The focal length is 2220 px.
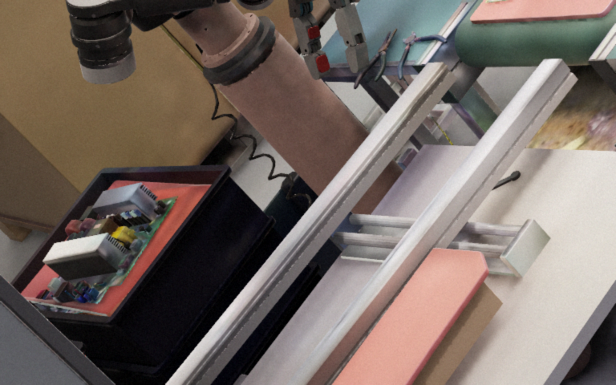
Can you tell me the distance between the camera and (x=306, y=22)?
4.124 metres

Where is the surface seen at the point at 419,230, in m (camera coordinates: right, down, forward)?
(0.177, 0.060, 3.502)

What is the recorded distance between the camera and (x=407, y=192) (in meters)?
3.858

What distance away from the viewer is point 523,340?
10.762 feet

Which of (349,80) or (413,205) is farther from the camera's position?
(349,80)

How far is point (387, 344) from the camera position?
3.364m

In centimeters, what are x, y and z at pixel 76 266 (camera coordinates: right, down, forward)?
(-48.3, 15.5, 463.4)

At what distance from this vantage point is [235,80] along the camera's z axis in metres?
4.145

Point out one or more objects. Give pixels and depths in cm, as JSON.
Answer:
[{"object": "side cutters", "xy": [407, 42], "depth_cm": 408.0}, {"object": "metal rail", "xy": [392, 133], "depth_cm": 384.6}, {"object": "salmon-pink board", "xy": [430, 285], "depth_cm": 340.6}, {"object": "circuit board", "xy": [83, 256], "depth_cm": 456.5}]

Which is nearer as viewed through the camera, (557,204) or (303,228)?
(557,204)

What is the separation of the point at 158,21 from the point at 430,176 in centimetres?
58.7

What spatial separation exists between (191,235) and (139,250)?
0.127m

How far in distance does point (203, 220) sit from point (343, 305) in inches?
32.55

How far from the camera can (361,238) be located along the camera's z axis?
3.761 meters

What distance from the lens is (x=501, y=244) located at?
138.17 inches

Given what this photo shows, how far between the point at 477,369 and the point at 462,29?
89.2cm

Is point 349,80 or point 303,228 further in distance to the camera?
point 349,80

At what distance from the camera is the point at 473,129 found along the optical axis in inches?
160.66
